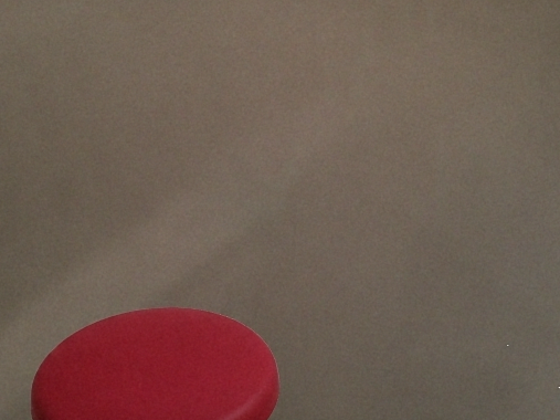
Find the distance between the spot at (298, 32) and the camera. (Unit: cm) 35.3 centimeters.
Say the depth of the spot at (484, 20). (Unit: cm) 35.8 centimeters.
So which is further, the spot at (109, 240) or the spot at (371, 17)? The spot at (371, 17).
